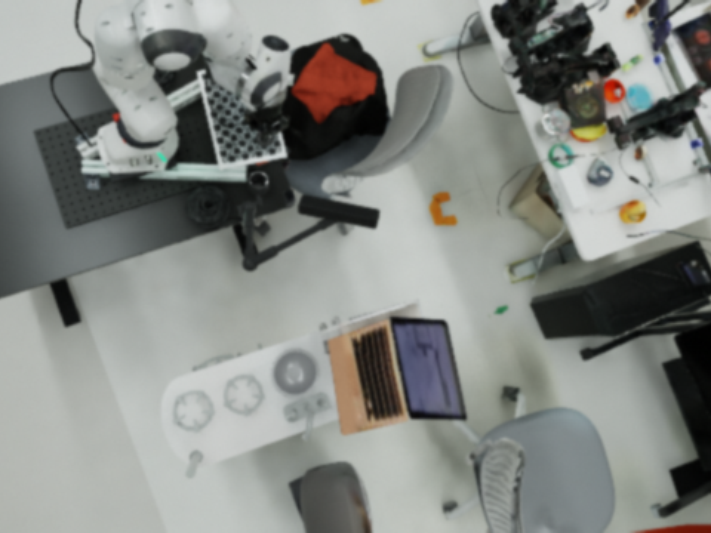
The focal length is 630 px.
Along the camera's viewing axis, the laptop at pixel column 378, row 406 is 5.9 feet out.
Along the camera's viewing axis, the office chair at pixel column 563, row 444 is 7.5 feet out.
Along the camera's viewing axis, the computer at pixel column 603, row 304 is 7.7 feet out.
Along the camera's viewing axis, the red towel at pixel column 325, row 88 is 6.6 feet out.
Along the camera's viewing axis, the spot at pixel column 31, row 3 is 8.7 feet out.
